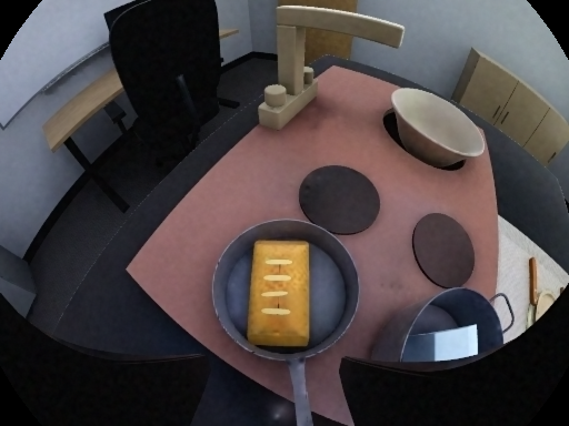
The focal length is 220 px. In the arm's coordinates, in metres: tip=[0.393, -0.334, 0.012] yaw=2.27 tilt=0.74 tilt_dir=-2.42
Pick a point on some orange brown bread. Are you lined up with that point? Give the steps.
Orange brown bread: at (280, 293)
Where the gripper would land, going straight down: (280, 352)
Error right in the picture ≈ 0.001 m
Error up in the picture ≈ 0.048 m
Picture right, in the arm's axes = (cos(yaw), sin(yaw)) = (cos(2.27), sin(2.27)) = (-0.644, 0.765)
Picture up, in the arm's axes = (-sin(yaw), cos(yaw)) = (-0.765, -0.644)
Move = error right × picture right + error up × picture up = 0.001 × (-0.644, 0.765) + 0.048 × (-0.765, -0.644) = (-0.037, -0.030) m
Target = tip + move = (0.393, -0.334) + (-0.037, -0.030) = (0.356, -0.364) m
Length of the move = √((-0.037)² + (-0.030)²) = 0.048 m
Lined up (within 0.02 m)? 0.048 ≥ 0.02, so no
